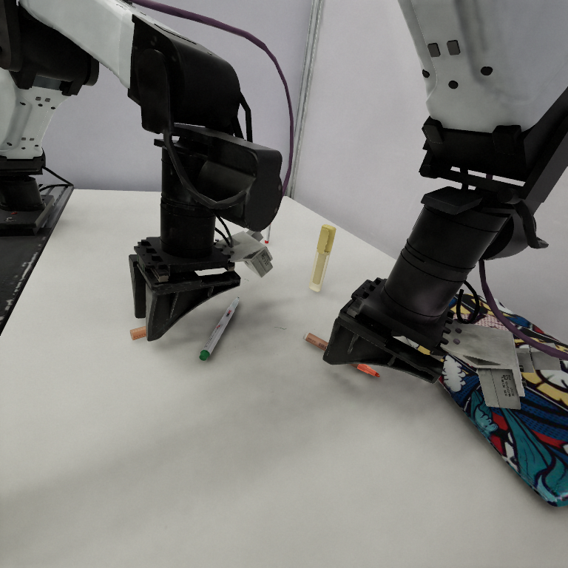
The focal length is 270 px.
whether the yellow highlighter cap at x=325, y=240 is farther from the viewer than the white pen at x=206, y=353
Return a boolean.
True
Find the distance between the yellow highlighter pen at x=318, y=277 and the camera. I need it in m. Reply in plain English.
The yellow highlighter pen at x=318, y=277 appears at a camera distance of 0.465 meters.
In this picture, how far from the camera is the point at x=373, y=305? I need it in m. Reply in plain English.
From the viewpoint of this photo, the point at x=373, y=305 is 0.255 meters away.
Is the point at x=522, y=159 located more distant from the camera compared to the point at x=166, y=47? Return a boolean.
False
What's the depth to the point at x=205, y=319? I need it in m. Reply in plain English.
The picture puts the point at x=205, y=319 at a depth of 0.376 meters.
